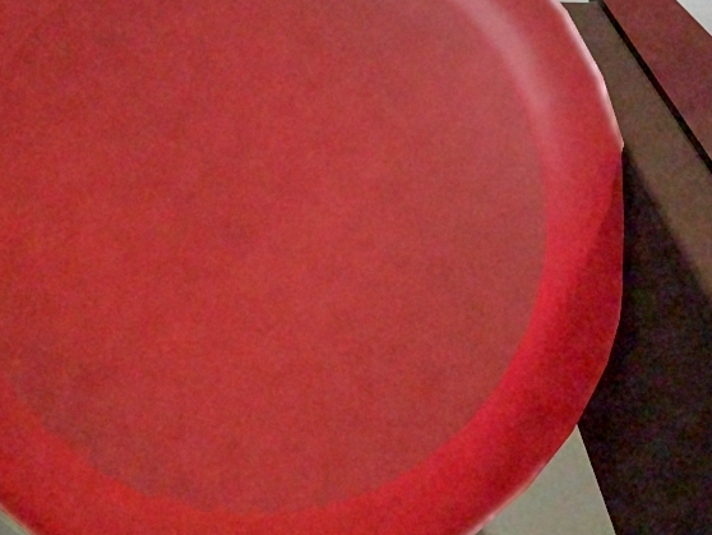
<question>What is the distance between the camera and pixel (346, 280)? In inches, please. Tell me briefly.</question>
<answer>Looks like 2.4 inches.</answer>
<question>How far back from the lens is pixel (571, 55)? In inches, please. Tell me briefly.</question>
<answer>Looks like 2.5 inches.</answer>
<question>Estimate the distance between the camera and pixel (28, 211). In inches, please. Tell me briefly.</question>
<answer>I'd estimate 2.4 inches.</answer>
